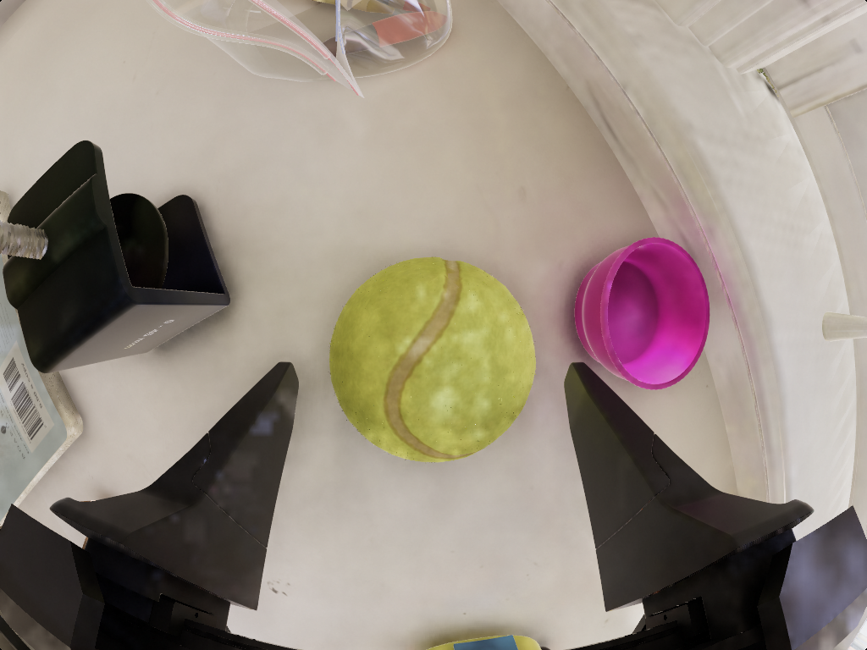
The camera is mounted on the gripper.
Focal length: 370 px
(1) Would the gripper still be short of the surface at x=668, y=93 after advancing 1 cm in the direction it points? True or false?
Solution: True.
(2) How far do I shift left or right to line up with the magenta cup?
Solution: Right 10.4 cm.
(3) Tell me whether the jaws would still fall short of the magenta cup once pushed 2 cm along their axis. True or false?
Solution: True.
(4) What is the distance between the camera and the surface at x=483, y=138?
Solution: 14.6 cm.
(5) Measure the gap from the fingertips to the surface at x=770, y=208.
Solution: 13.1 cm.
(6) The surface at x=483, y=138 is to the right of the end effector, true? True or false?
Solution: True.
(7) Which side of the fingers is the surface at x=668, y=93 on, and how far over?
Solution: Right 7.0 cm.
